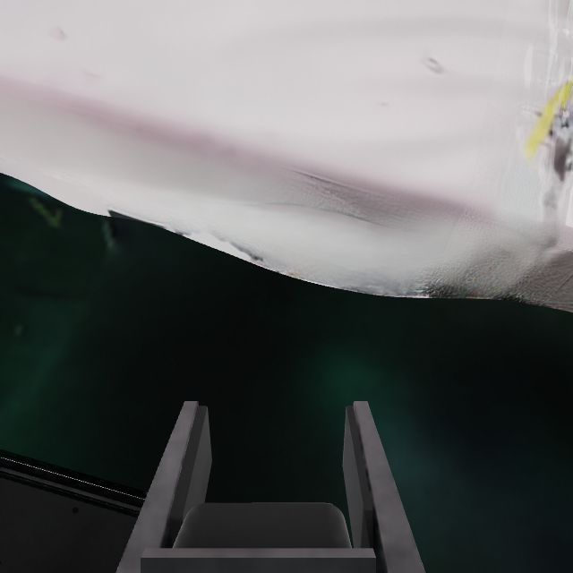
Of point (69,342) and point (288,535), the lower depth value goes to point (288,535).
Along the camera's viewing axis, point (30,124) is forty centimetres out.
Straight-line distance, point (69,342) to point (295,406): fifty-two centimetres.
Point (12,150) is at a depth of forty-four centimetres.
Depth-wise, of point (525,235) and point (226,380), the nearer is point (525,235).
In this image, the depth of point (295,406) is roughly one hundred seven centimetres.
